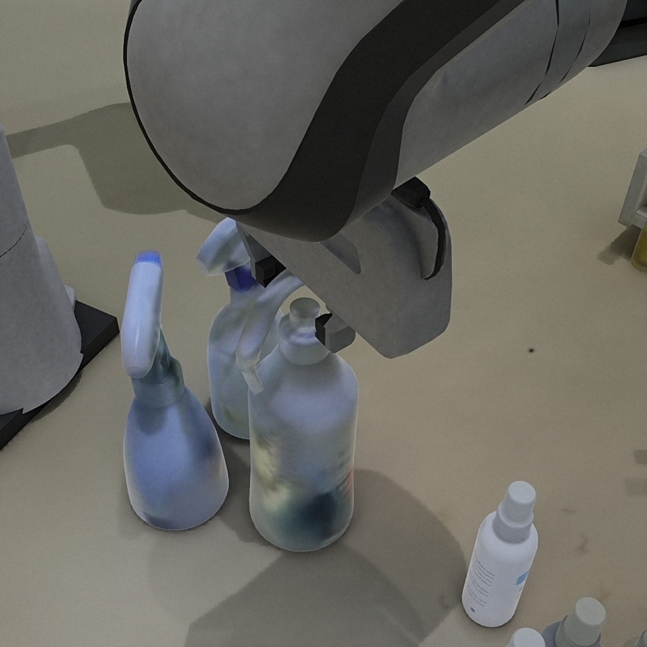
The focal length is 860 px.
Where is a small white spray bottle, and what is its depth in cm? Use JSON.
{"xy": [491, 589], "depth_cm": 54.8}
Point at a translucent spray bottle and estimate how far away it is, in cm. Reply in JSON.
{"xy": [308, 404], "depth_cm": 52.3}
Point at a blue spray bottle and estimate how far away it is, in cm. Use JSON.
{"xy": [172, 498], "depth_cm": 60.4}
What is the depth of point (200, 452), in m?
0.595
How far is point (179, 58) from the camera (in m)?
0.226
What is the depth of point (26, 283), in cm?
64.7
